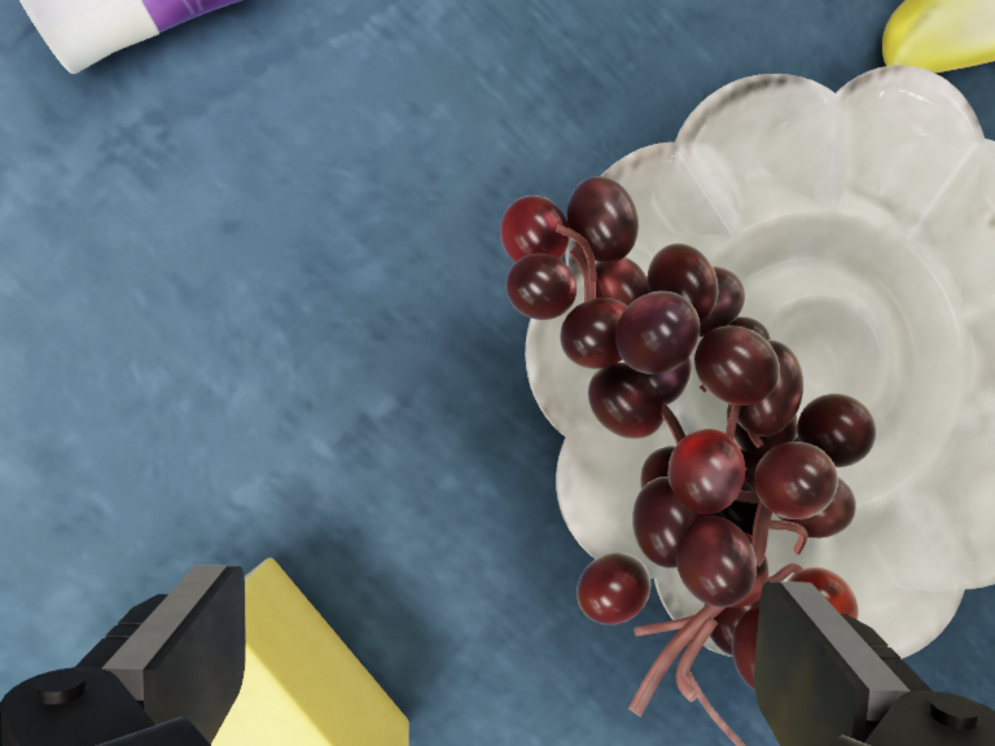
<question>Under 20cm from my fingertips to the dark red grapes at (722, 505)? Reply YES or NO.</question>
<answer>YES</answer>
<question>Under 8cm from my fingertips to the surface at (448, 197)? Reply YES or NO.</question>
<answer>NO</answer>
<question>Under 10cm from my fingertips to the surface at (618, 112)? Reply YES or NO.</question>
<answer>NO</answer>
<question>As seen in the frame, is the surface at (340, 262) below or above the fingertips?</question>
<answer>above</answer>
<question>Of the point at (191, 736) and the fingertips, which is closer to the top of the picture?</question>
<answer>the fingertips</answer>
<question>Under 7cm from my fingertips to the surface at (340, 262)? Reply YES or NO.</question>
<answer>NO</answer>
